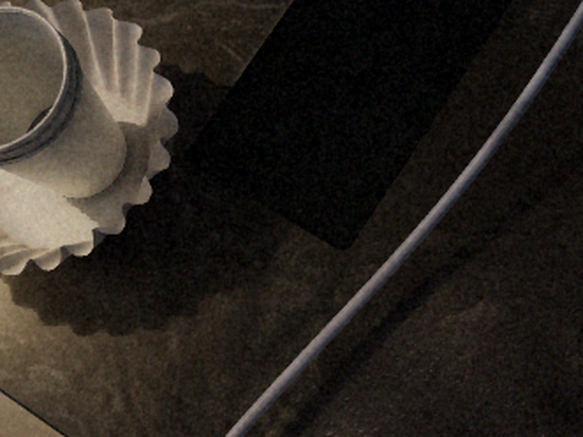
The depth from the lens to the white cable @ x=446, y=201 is 70 centimetres.
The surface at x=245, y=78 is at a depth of 80 centimetres.
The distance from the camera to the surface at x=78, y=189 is 77 centimetres.
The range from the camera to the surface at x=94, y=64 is 80 centimetres.
